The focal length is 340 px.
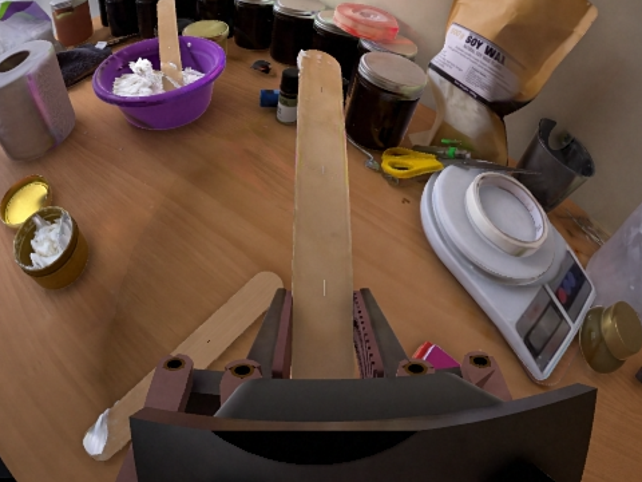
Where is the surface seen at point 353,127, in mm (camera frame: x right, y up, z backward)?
(37, 125, -363)

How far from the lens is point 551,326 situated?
26.7cm

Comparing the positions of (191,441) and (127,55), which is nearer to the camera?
(191,441)

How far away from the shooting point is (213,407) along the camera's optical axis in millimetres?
77

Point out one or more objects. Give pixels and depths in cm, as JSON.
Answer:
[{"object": "brown wax bag", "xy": [482, 59], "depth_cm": 28.2}, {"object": "wooden spatula", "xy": [318, 234], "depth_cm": 15.1}, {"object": "white kitchen scale", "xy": [508, 295], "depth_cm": 27.3}]

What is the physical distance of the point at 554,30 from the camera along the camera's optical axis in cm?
23.9

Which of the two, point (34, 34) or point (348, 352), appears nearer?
point (348, 352)

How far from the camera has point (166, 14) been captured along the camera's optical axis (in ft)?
1.160

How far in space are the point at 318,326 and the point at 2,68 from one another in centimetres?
43.3

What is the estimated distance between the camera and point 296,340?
0.131m

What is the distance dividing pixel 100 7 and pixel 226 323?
2.103 feet

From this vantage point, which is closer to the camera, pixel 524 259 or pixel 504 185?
pixel 524 259

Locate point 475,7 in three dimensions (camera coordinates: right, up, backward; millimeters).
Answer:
(172, 252, -284)

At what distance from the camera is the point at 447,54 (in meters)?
0.314

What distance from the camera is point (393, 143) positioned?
1.211 feet

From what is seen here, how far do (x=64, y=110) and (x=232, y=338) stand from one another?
0.325m

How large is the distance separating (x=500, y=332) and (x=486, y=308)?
28mm

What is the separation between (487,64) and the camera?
0.282 metres
